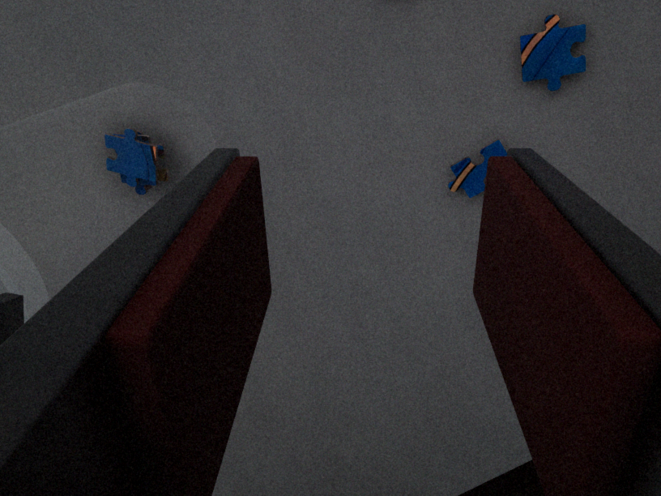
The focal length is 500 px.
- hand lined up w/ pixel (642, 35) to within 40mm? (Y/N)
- N.
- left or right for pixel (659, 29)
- From the hand's current position, pixel (659, 29) is to the right.
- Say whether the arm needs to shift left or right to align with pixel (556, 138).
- Relative to the end effector, pixel (556, 138) falls on the right.
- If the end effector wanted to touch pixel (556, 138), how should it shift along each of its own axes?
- In the end effector's own frame, reaching pixel (556, 138) takes a move of 68mm to the right, 16mm down and 107mm forward.
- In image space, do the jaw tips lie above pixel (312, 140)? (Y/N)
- N.
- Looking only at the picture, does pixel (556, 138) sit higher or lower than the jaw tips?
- Pixel (556, 138) is higher in the picture.
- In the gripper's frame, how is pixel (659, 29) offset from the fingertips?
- The hand-frame displacement from the fingertips to pixel (659, 29) is 93mm to the right, 20mm up and 103mm forward.
